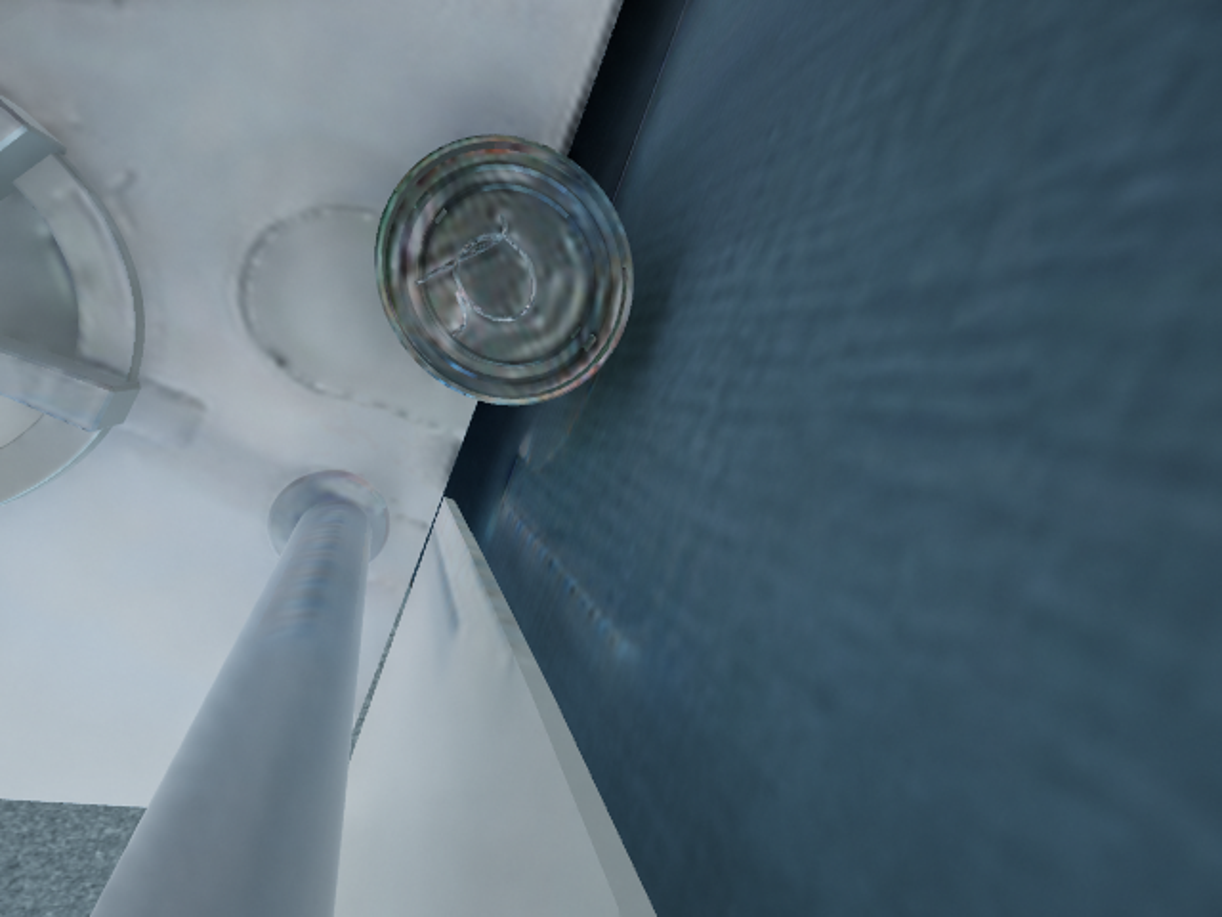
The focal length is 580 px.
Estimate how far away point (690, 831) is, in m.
0.093
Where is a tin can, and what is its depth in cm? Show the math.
Pixel: (512, 245)
Edge pixels: (504, 136), (504, 404)
Span in the image = 404 - 136 = 268 px
Real span ≈ 6.5 cm
Depth = focal length × real span / span in the image = 580 × 6.5 / 268 = 14.1 cm
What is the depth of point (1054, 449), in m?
0.063
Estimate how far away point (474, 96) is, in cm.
20.5
